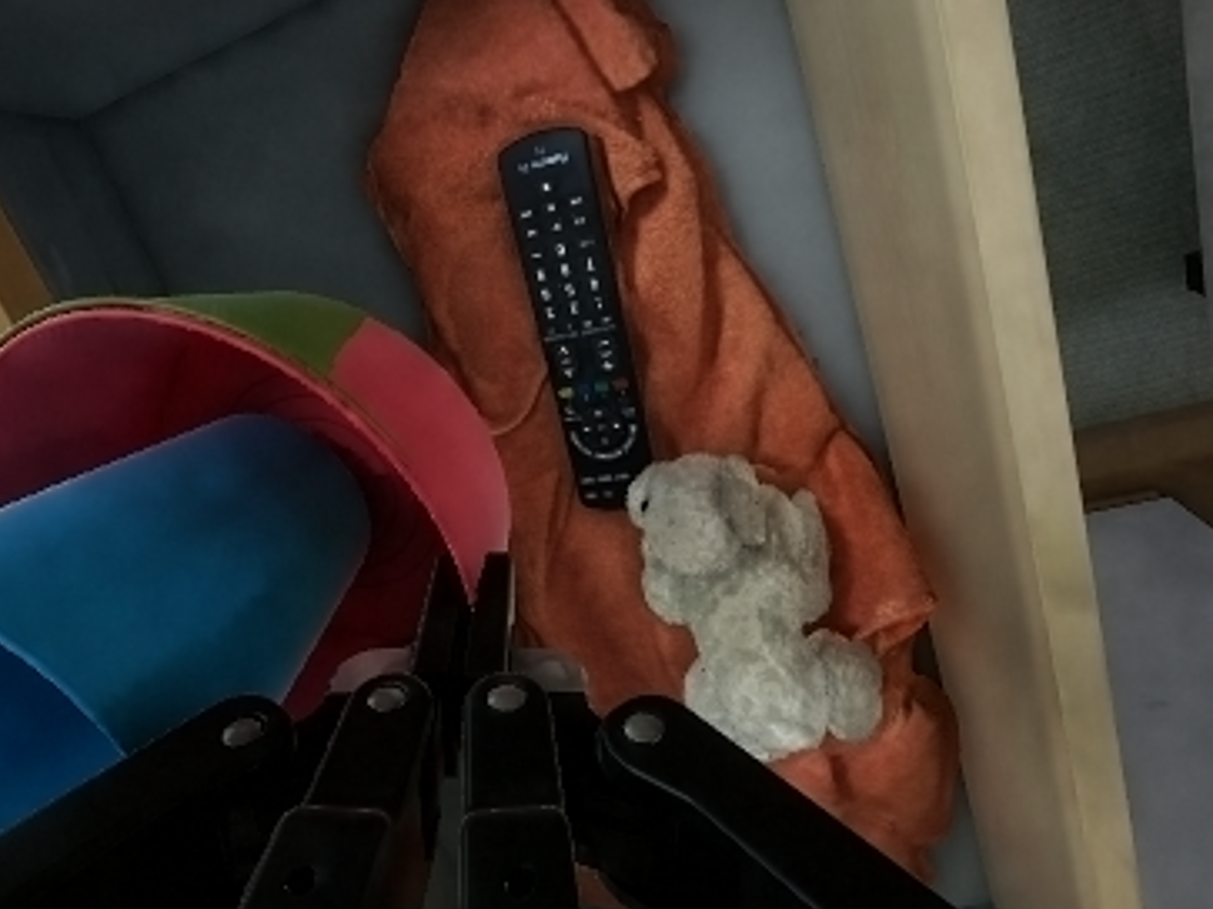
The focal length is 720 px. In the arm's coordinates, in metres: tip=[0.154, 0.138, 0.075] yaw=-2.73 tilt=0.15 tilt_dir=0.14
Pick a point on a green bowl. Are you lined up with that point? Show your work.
Green bowl: pixel (305, 332)
Going straight down, the gripper lands at: (500, 532)
Error right in the picture ≈ -0.031 m
Error up in the picture ≈ 0.053 m
Picture right, in the arm's axes = (cos(yaw), sin(yaw)) = (cos(-2.73), sin(-2.73)) = (-0.916, -0.400)
Picture up, in the arm's axes = (-sin(yaw), cos(yaw)) = (0.400, -0.916)
Move = error right * picture right + error up * picture up = -0.031 * (-0.916, -0.400) + 0.053 * (0.400, -0.916) = (0.050, -0.036) m
New position = tip + move = (0.154, 0.138) + (0.050, -0.036) = (0.204, 0.102) m
Distance to move = sqrt(0.050^2 + (-0.036)^2) = 0.062 m
Lined up (within 0.02 m)? 0.062 >= 0.02, so no
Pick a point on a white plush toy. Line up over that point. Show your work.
White plush toy: pixel (713, 529)
Going straight down, the gripper lands at: (500, 532)
Error right in the picture ≈ 0.071 m
Error up in the picture ≈ -0.087 m
Picture right, in the arm's axes = (cos(yaw), sin(yaw)) = (cos(-2.73), sin(-2.73)) = (-0.916, -0.400)
Picture up, in the arm's axes = (-sin(yaw), cos(yaw)) = (0.400, -0.916)
Move = error right * picture right + error up * picture up = 0.071 * (-0.916, -0.400) + (-0.087) * (0.400, -0.916) = (-0.100, 0.051) m
New position = tip + move = (0.154, 0.138) + (-0.100, 0.051) = (0.054, 0.189) m
Distance to move = sqrt((-0.100)^2 + 0.051^2) = 0.112 m
Lined up to begin with (within 0.02 m)? 0.112 >= 0.02, so no
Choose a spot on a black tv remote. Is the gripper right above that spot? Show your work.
Black tv remote: pixel (549, 195)
Going straight down, the gripper lands at: (500, 532)
Error right in the picture ≈ -0.020 m (measured in the arm's xy plane; from this camera angle, the point appears right of the landing spot)
Error up in the picture ≈ 0.071 m
Picture right, in the arm's axes = (cos(yaw), sin(yaw)) = (cos(-2.73), sin(-2.73)) = (-0.916, -0.400)
Picture up, in the arm's axes = (-sin(yaw), cos(yaw)) = (0.400, -0.916)
Move = error right * picture right + error up * picture up = -0.020 * (-0.916, -0.400) + 0.071 * (0.400, -0.916) = (0.047, -0.057) m
New position = tip + move = (0.154, 0.138) + (0.047, -0.057) = (0.201, 0.081) m
Distance to move = sqrt(0.047^2 + (-0.057)^2) = 0.074 m
Lined up (within 0.02 m)? 0.074 >= 0.02, so no
